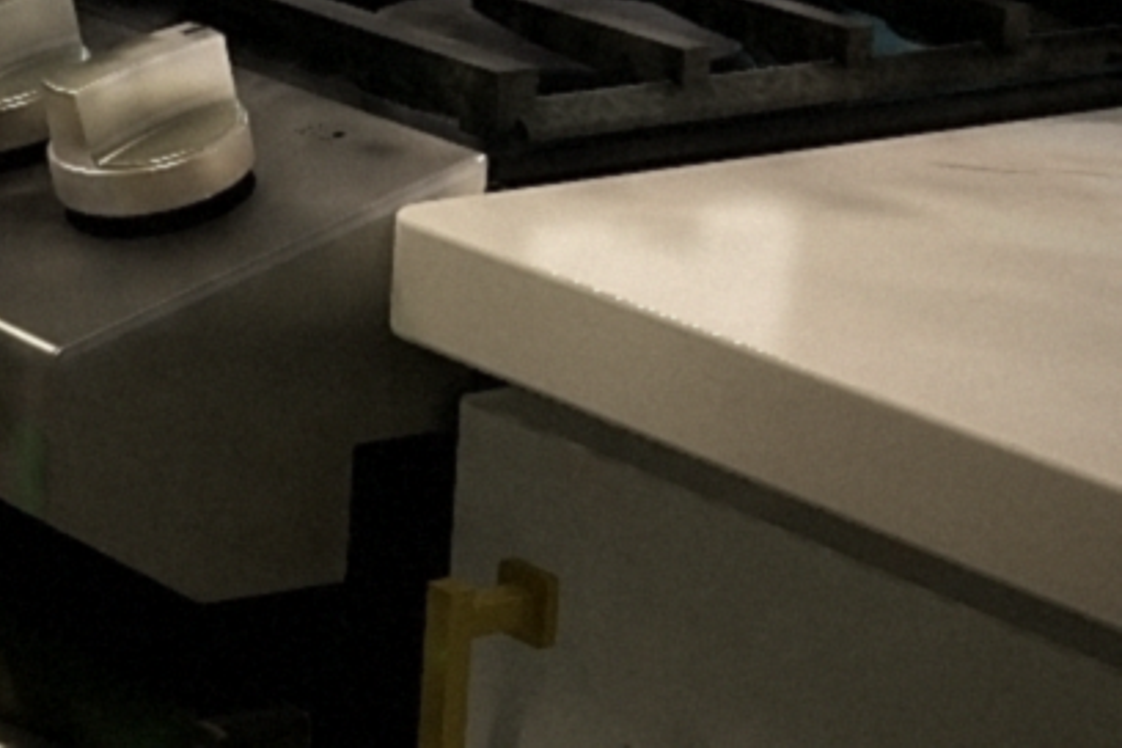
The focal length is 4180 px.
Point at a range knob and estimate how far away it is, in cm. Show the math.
Position in the image: (114, 160)
Opposite edges: (47, 156), (236, 98)
Apparent size = √((236 − 47)² + (156 − 98)²) = 198 px
Actual size ≈ 5.0 cm
Depth = focal length × actual size ÷ apparent size = 4180 × 5.0 ÷ 198 = 105.6 cm
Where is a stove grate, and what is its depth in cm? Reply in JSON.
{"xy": [477, 97], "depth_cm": 108.2}
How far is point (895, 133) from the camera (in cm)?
114.7
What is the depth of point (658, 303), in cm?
96.4
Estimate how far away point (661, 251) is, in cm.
101.1
